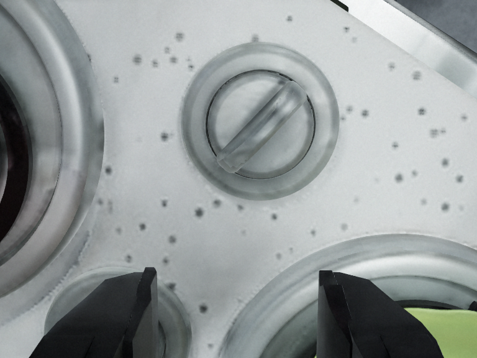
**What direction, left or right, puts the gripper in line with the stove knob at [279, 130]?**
Right.

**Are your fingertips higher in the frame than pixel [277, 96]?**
No.

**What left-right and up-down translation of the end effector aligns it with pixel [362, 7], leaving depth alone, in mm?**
Go 66mm right and 82mm up.

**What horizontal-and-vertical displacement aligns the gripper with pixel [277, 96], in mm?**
13mm right and 49mm up.

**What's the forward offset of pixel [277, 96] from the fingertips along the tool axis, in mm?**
54mm forward.

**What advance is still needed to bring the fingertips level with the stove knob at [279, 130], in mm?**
Roughly 58mm.

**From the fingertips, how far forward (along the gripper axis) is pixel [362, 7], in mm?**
Still 196mm.

